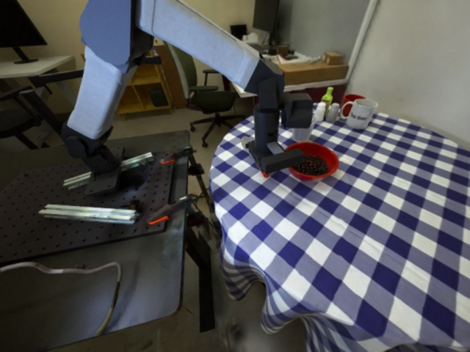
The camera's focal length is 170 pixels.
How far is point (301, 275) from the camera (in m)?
0.338
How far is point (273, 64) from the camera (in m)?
0.317
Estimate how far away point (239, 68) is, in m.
0.284
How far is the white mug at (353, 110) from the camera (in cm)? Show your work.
Physical size ≈ 12.0 cm
Edges: (343, 105), (370, 118)
Apparent size = sqrt((370 - 343)^2 + (118 - 105)^2) = 30 px
Depth = focal length * physical size / apparent size = 170 * 12.0 / 30 = 68.0 cm
